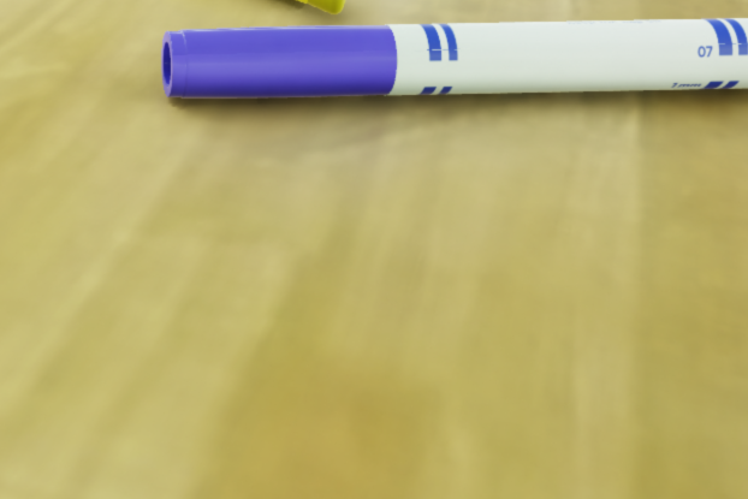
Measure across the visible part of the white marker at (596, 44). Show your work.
Real size ≈ 1.5 cm
Edge pixels: (596, 20), (598, 91)
Size in the image = √((598 - 596)² + (91 - 20)²) = 71 px
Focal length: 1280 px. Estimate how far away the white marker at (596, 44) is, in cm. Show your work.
Distance from the camera = focal length · real size / size in the image = 1280 · 1.5 / 71 = 27.0 cm
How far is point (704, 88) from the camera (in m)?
0.272
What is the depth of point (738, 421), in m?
0.180
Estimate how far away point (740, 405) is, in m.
0.183
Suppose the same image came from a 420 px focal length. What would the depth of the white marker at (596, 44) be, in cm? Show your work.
Distance from the camera = focal length · real size / size in the image = 420 · 1.5 / 71 = 8.9 cm
